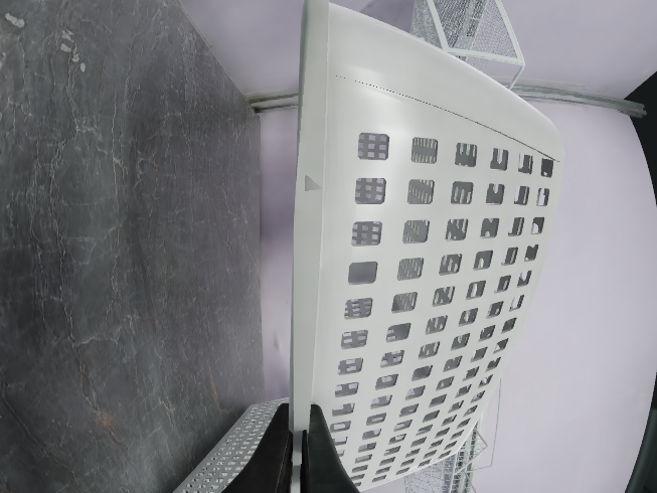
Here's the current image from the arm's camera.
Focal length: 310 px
Looking at the spot at pixel (525, 311) and the white plastic basket at (398, 101), the one further back is the spot at pixel (525, 311).
In this image, the depth of the white mesh hanging basket at (434, 14) is roughly 26.4 centimetres.
As the crow flies, the white plastic basket at (398, 101) to the white mesh hanging basket at (434, 14) is 31.4 centimetres.
The distance between the lens and the spot at pixel (452, 95) is 7.1 centimetres.
The camera's distance to the spot at pixel (124, 242) is greater than its distance to the spot at pixel (387, 78) by 14.3 centimetres.
Measured from the camera, the closer of the spot at pixel (24, 338) and the spot at pixel (118, 204) is the spot at pixel (24, 338).
Taking depth into account, the spot at pixel (118, 204) and the spot at pixel (452, 95) are 23.4 centimetres apart.
The spot at pixel (370, 18) has a depth from the camera of 7.0 centimetres.
